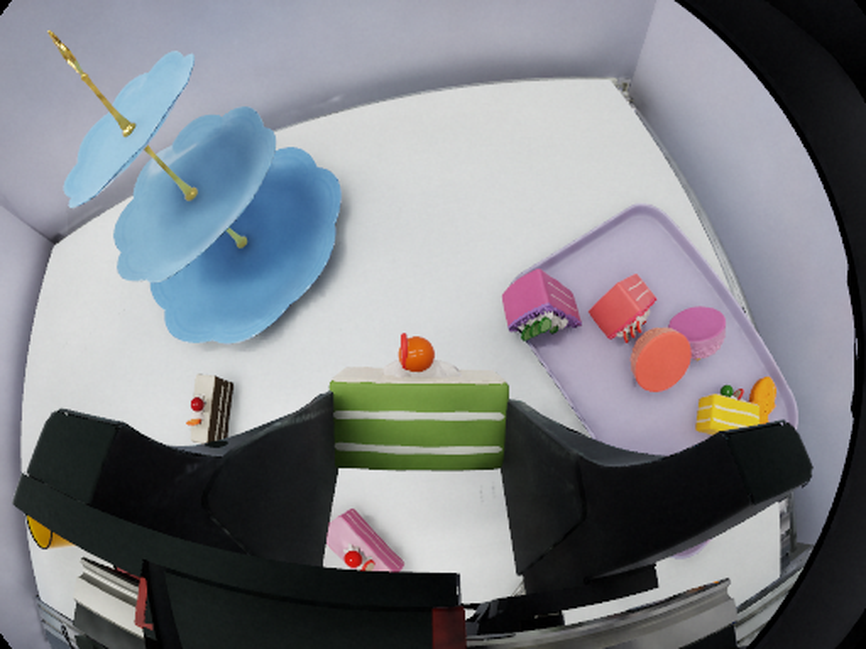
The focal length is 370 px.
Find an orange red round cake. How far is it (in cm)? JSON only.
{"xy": [670, 355], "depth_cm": 26.0}
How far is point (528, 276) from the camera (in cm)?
27.8
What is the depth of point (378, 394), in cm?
12.5
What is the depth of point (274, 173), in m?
0.408
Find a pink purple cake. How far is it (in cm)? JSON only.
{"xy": [704, 330], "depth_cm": 25.8}
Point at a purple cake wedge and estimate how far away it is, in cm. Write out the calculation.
Position in the image: (523, 299)
Endpoints: (529, 272), (546, 331)
Size in pixels = √((546 - 529)² + (331 - 272)²) = 61 px
Actual size ≈ 4.8 cm
Distance from the camera = focal length · actual size / size in pixels = 370 · 4.8 / 61 = 29.1 cm
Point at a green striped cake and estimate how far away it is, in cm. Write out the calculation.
Position in the image: (372, 403)
Endpoints: (333, 402), (506, 402)
Size in pixels = 506 - 333 = 173 px
Actual size ≈ 6.2 cm
Distance from the camera = focal length · actual size / size in pixels = 370 · 6.2 / 173 = 13.3 cm
